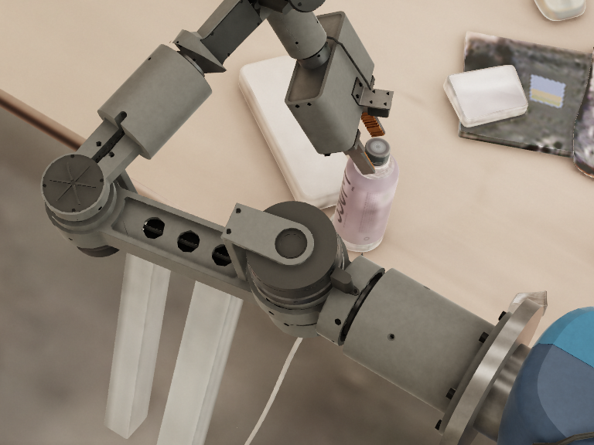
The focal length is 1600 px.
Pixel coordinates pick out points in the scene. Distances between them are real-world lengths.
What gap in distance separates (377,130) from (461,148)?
252 millimetres

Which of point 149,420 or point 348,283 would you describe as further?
point 149,420

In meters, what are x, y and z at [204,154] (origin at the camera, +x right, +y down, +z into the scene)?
(-0.118, -0.087, 2.035)

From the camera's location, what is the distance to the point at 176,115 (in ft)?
5.16

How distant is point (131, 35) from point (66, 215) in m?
0.63

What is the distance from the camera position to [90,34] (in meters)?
2.13

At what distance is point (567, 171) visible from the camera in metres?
2.08

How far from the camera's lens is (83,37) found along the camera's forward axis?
212.9cm

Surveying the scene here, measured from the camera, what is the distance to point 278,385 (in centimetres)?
206.9

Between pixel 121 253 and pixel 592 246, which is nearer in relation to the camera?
pixel 592 246

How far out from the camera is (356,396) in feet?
8.91

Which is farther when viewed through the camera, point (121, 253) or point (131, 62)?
point (121, 253)

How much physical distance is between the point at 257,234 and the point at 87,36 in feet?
2.55

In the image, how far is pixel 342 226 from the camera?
193.7 cm

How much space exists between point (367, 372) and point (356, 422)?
0.326 feet

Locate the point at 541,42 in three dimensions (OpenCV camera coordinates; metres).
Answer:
(0.338, -0.249, 2.208)

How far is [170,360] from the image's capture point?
272.0cm
